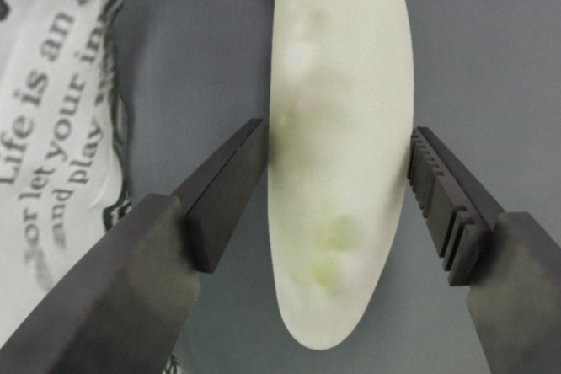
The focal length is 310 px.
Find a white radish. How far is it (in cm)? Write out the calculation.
Position in the image: (316, 173)
Opposite edges: (270, 89), (413, 86)
Span in the image = √((413 - 270)² + (89 - 86)²) = 143 px
Actual span ≈ 3.9 cm
Depth = focal length · actual span / span in the image = 310 · 3.9 / 143 = 8.5 cm
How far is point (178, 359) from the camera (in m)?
0.181
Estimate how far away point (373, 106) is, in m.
0.075
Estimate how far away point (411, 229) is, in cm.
17.4
